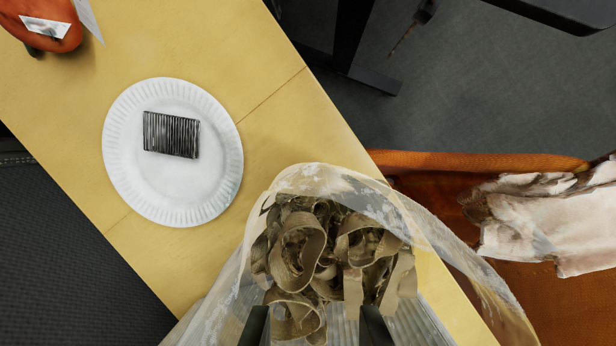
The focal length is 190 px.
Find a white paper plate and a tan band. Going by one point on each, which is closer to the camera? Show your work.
White paper plate: at (178, 184), depth ≈ 31.0 cm
Tan band: at (388, 299), depth ≈ 13.3 cm
Compare the depths: 13.3 < 31.0
Answer: tan band
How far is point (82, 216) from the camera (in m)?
0.37
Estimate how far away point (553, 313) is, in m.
0.38
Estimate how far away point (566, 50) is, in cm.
85.1
